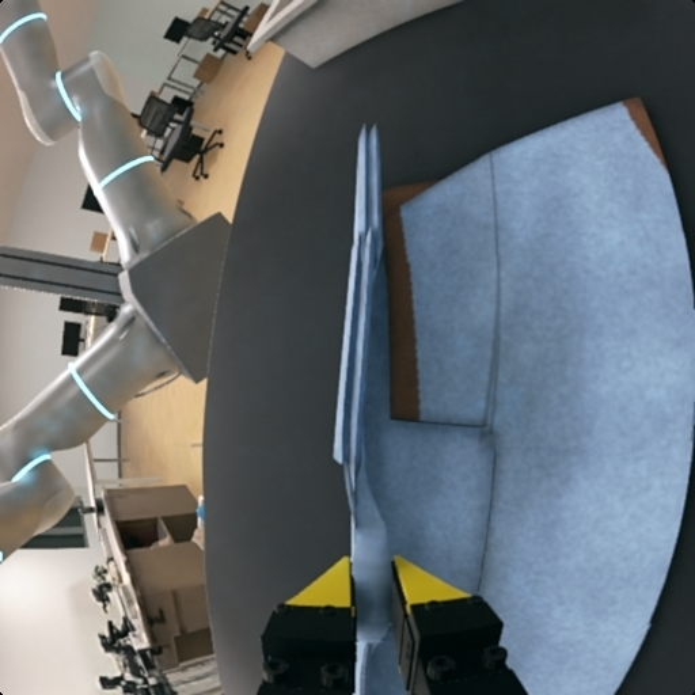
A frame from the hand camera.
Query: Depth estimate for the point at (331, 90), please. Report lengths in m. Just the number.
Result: 0.242
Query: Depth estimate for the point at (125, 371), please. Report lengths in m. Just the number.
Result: 0.466
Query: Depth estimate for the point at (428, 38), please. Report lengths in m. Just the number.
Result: 0.170
